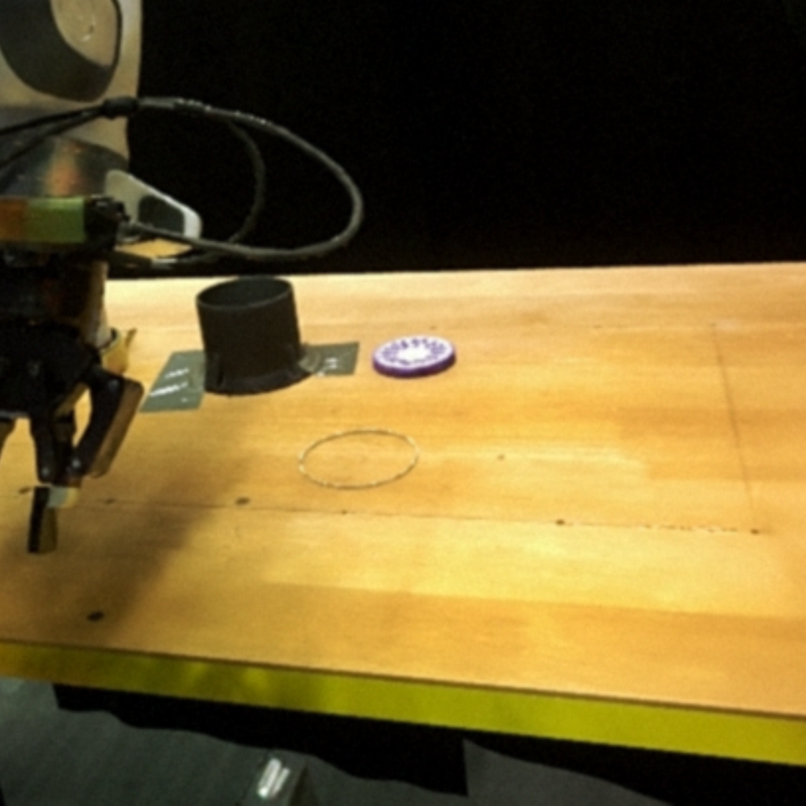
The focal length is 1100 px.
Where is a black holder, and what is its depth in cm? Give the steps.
Pixel: (265, 342)
Edges: (201, 342), (299, 329)
Size in the image = √((299 - 201)² + (342 - 329)²) = 99 px
Actual size ≈ 7.9 cm
Distance = focal length · actual size / size in the image = 1100 · 7.9 / 99 = 87.8 cm
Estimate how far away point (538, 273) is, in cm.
103.0
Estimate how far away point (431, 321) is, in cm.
94.9
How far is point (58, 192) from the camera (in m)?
0.600
